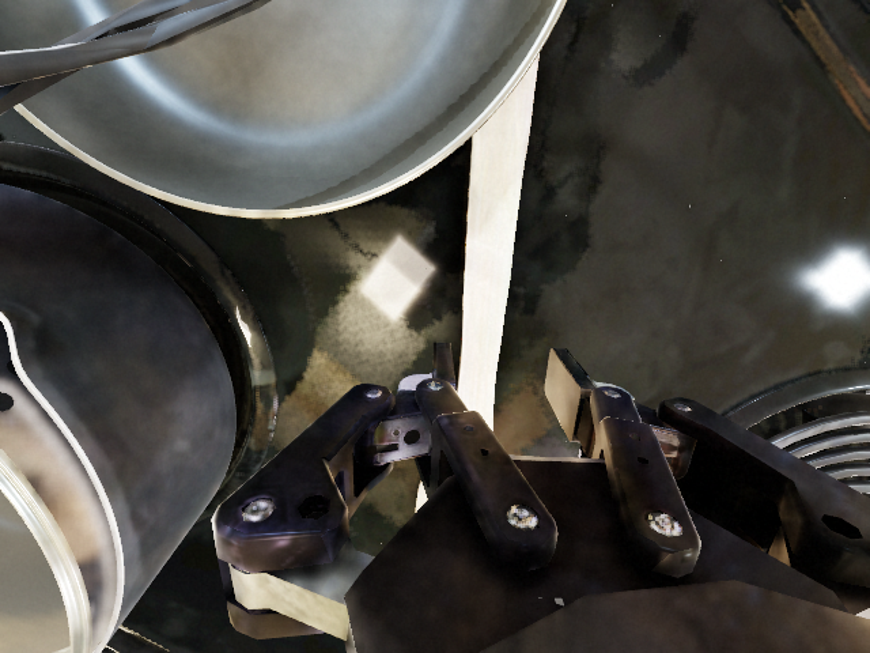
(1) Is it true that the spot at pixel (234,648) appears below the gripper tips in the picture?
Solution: Yes.
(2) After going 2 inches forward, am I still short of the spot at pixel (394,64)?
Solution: no
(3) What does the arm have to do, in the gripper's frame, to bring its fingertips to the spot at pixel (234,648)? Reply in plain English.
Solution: The TCP reaches the spot at pixel (234,648) after a tool-frame translation of 6.9 inches to the left, 9.8 inches down and 1.6 inches forward.
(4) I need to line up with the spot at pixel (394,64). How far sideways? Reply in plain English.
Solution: Measured left/right from the fingertips, the spot at pixel (394,64) sits 1.7 inches to the left.
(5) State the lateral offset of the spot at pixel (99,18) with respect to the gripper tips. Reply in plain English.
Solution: I need to move sideways to line up with the spot at pixel (99,18), and the move is 6.1 inches to the left.
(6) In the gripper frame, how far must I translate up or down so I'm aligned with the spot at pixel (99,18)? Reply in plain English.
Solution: Looking through the wrist camera, the vertical separation between the gripper's forward line and the spot at pixel (99,18) is 5.3 inches up.
